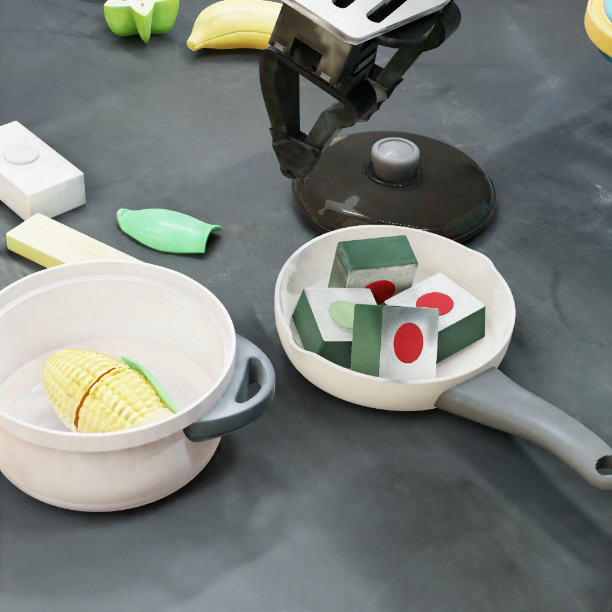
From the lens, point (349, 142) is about 30.5 in away.
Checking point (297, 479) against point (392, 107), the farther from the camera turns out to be point (392, 107).
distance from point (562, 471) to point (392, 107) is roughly 12.7 in
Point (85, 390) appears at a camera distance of 22.6 in.
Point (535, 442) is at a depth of 22.5 in.
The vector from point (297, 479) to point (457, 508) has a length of 2.8 in.
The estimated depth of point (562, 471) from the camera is 23.5 in.
